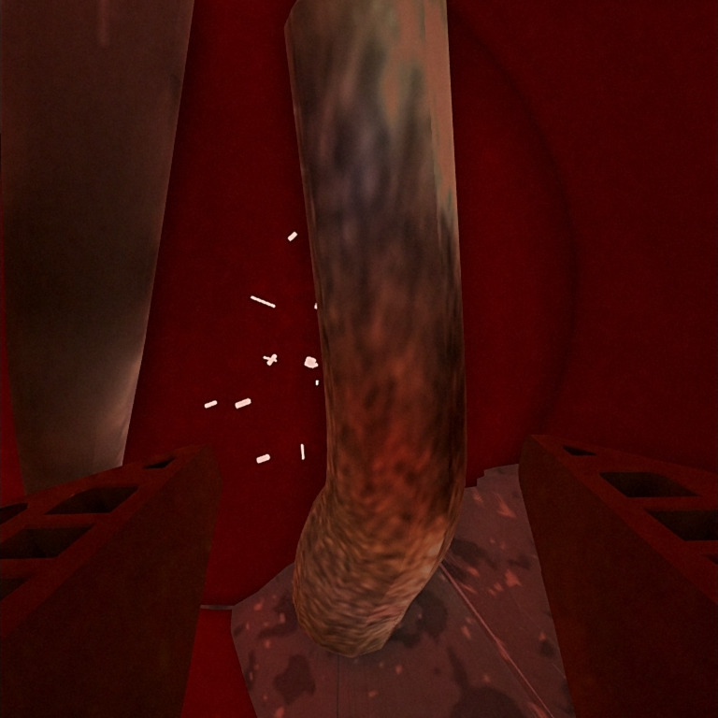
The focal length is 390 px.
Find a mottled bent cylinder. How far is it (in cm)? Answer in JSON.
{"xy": [358, 194], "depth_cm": 7.7}
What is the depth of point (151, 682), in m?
0.064
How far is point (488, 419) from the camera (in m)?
0.143
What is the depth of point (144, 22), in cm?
7.0
